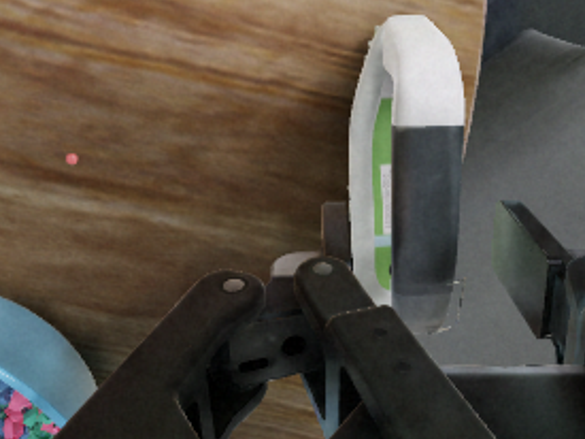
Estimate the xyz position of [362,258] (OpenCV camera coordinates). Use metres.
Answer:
(0.025, 0.013, 0.212)

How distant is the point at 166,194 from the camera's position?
0.236 m

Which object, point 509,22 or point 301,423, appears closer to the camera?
point 301,423

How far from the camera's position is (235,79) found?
0.216 m

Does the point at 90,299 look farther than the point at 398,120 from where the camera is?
Yes

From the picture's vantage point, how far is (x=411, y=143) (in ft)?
0.518

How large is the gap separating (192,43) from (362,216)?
3.48 inches

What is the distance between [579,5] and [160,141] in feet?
3.943

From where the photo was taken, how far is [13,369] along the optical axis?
0.195m

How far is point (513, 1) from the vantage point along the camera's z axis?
115.3cm

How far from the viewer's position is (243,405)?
12.1cm

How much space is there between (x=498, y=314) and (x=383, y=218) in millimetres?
896

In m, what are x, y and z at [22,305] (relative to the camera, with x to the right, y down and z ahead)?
(-0.116, 0.036, 0.259)

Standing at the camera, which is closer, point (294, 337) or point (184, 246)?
point (294, 337)

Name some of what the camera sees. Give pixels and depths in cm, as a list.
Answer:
- brush (407,116): 15.6 cm

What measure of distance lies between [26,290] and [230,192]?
99 mm

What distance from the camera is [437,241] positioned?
0.166 m

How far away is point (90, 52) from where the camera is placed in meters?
0.212
